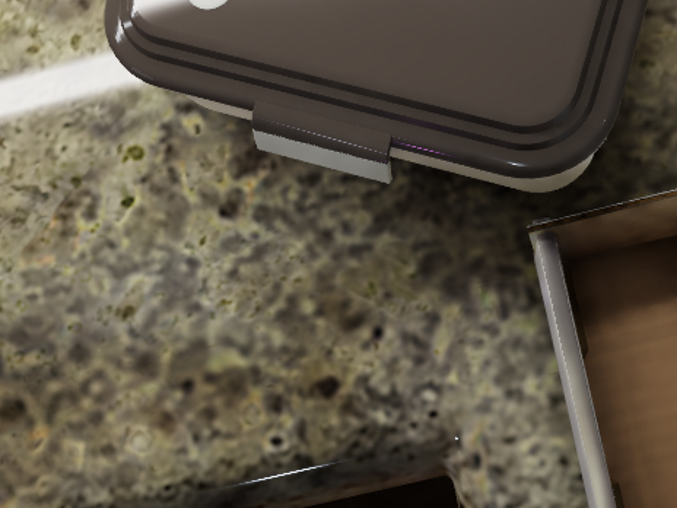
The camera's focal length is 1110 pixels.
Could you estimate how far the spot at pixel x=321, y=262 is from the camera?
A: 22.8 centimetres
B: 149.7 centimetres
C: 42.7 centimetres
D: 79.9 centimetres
C: 42.7 centimetres
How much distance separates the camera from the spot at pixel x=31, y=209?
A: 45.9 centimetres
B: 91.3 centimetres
A: 45.9 centimetres
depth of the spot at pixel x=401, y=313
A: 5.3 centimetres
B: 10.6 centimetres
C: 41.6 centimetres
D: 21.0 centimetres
C: 41.6 centimetres
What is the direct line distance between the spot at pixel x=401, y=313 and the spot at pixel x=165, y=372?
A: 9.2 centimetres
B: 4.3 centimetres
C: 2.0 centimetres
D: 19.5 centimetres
A: 9.2 centimetres
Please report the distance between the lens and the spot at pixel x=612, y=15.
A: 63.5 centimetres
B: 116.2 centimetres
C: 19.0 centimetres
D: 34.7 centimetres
D: 34.7 centimetres
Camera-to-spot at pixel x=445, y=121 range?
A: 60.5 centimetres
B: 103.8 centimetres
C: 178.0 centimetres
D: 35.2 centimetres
D: 35.2 centimetres
